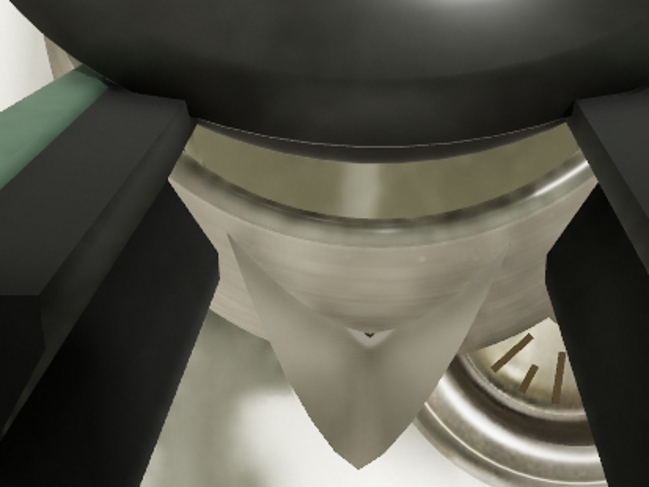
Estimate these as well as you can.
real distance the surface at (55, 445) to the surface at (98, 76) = 1.6 inches
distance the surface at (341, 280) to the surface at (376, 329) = 1.2 inches
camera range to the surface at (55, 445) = 2.5 inches
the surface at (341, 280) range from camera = 5.8 inches
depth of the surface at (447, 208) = 10.8 inches
